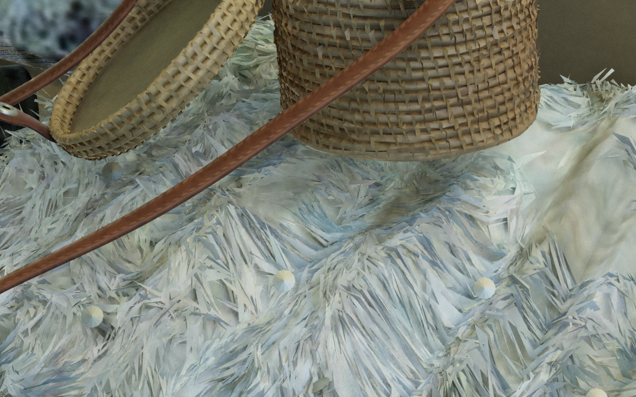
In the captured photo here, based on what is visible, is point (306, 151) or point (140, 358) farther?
point (306, 151)

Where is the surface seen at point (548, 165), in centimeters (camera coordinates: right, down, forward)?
(12.8, -1.8, 109.6)

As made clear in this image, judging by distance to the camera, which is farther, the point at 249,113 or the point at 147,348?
the point at 249,113

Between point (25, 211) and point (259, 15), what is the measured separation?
53.8 cm

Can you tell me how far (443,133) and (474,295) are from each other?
0.092 metres

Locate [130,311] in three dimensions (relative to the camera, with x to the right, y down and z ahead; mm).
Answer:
(-91, 55, 957)

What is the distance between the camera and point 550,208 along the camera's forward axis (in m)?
1.045

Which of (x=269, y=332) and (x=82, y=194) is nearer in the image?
(x=269, y=332)

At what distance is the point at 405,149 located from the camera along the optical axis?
951 mm

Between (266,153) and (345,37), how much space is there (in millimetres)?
144

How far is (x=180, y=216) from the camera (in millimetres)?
1025

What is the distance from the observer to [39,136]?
1.116 meters

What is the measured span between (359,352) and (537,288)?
0.125 metres

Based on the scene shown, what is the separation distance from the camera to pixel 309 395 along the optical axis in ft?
2.977

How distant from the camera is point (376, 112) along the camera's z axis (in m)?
0.949

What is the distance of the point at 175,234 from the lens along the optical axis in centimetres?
99.5

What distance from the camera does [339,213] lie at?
1038 millimetres
